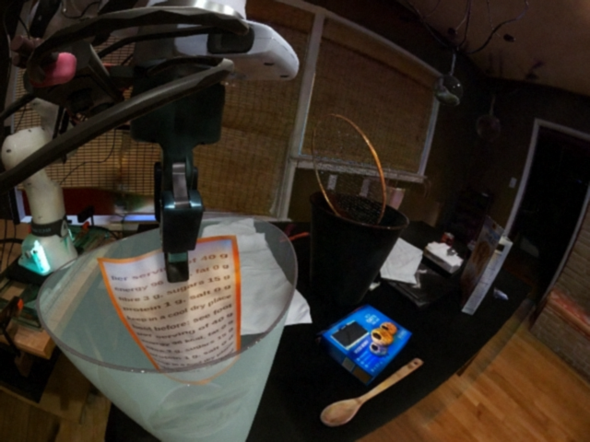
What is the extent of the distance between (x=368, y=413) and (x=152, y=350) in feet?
1.311

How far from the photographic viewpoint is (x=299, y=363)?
0.483 m

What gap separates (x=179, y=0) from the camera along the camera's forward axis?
4.35 inches

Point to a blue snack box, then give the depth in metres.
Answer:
[370,329], 0.558 metres

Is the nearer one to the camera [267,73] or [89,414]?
[267,73]

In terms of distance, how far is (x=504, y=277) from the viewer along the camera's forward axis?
40.00 inches

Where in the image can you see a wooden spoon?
[339,409]

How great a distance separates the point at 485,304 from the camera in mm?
772

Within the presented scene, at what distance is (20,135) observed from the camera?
312mm

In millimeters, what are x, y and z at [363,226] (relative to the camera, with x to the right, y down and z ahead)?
(150, 11, 545)

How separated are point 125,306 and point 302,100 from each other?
1629 mm

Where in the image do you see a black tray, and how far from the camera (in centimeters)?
(443,273), 94.6 centimeters

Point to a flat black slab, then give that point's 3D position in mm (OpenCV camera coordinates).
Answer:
(400, 292), at (346, 234, 768)

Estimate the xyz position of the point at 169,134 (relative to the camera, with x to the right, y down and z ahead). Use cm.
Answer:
(-8.4, -5.8, 15.0)

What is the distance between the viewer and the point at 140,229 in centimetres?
87.5

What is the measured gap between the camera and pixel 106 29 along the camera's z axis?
0.041m

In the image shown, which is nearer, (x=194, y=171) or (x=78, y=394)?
(x=194, y=171)

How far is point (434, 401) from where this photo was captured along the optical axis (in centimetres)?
106.8

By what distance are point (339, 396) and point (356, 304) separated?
0.326m

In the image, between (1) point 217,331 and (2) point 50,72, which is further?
(1) point 217,331

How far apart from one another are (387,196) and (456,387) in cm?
131.3
